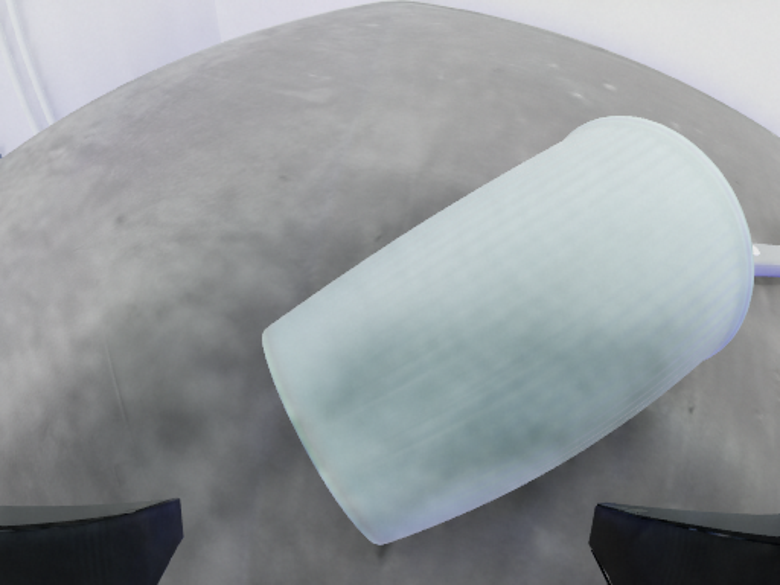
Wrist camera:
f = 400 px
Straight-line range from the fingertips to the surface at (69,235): 22.6 cm.
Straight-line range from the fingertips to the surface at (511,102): 29.4 cm.
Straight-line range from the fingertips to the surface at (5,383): 17.5 cm.
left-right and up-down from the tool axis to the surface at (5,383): Left 16.8 cm / up 1.8 cm.
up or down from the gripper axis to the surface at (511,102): Up.
